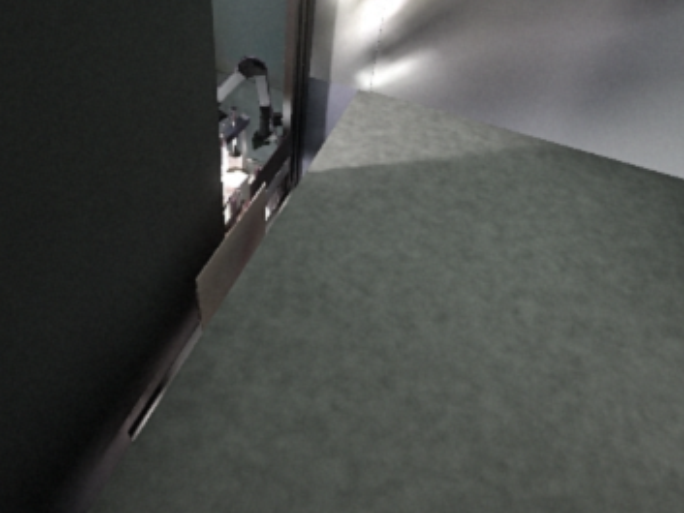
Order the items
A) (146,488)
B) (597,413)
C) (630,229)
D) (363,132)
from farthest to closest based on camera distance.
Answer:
(363,132), (630,229), (597,413), (146,488)

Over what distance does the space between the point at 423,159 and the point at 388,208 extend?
0.352 meters

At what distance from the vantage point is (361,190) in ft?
6.625

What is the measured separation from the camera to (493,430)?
4.620 feet

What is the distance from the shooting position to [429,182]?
2.100 m

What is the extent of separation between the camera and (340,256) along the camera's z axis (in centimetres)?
177.5

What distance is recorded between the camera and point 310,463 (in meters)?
1.287

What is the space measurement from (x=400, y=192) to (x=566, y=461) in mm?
1077

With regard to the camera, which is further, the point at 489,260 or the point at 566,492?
the point at 489,260

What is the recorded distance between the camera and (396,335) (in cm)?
158.1

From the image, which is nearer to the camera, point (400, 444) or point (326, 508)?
point (326, 508)

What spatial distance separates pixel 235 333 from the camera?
1.517m

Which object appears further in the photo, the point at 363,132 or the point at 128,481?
the point at 363,132

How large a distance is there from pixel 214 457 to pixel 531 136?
1.909 m

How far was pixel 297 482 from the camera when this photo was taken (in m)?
1.251

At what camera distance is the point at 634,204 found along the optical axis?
2165mm

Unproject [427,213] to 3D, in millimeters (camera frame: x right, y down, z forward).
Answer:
(309, -154, 1974)

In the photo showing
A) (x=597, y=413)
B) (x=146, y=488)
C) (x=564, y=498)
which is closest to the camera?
(x=146, y=488)

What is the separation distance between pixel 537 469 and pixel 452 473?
22.4 cm

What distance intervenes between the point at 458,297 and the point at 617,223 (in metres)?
0.799

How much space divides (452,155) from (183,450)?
5.098ft

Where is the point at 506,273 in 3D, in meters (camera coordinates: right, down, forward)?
(0.550, 0.059, 1.813)

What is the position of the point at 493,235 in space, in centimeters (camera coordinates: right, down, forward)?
(53.8, -7.5, 193.8)
